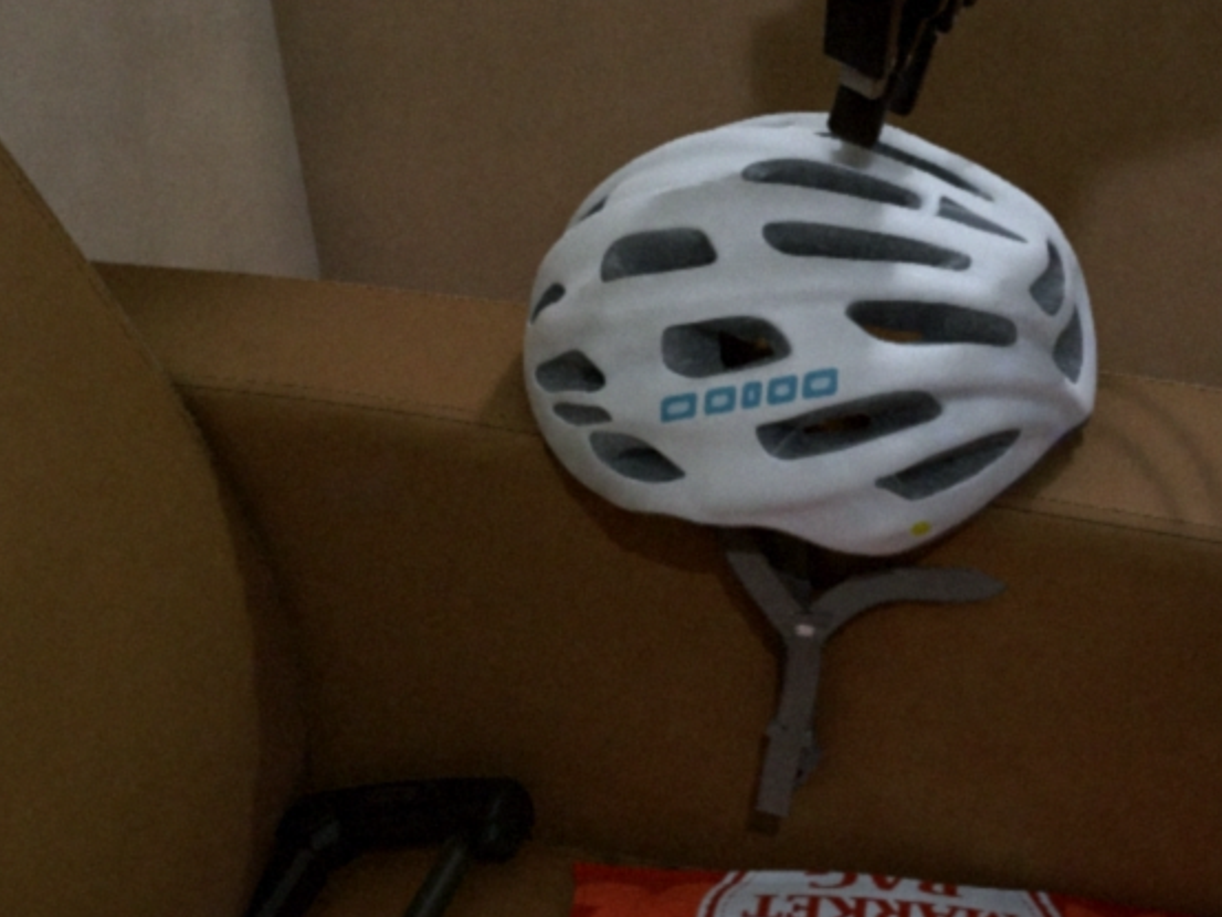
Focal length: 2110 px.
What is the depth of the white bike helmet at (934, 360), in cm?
87.3
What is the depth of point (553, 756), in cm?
107.5
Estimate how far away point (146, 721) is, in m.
0.955
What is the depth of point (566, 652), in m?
1.028
